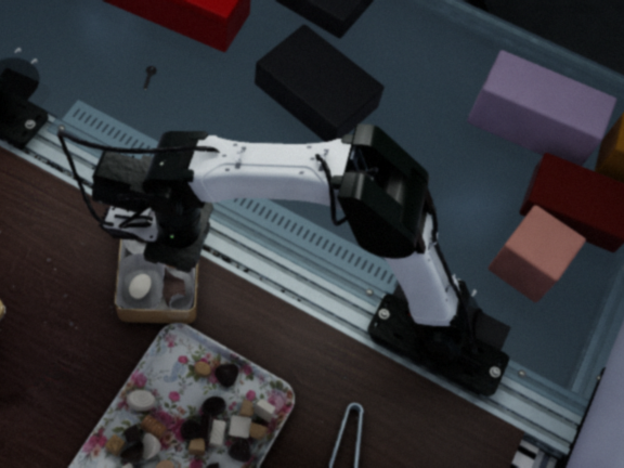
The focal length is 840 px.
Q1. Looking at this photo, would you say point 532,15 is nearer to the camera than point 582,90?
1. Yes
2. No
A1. 2. No

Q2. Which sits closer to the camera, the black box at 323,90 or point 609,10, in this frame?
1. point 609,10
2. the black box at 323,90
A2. 2. the black box at 323,90

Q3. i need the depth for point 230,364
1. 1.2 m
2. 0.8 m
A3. 1. 1.2 m

